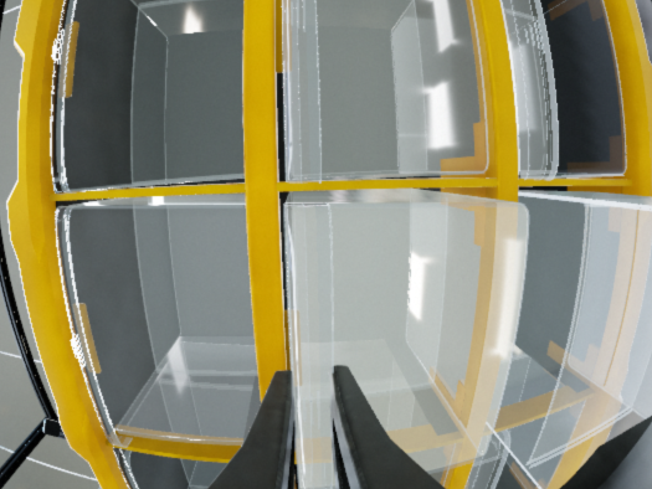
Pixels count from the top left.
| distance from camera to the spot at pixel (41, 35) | 3 inches |
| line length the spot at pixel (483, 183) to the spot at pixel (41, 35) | 7 inches |
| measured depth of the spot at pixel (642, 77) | 4 inches |
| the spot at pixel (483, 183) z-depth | 5 inches |
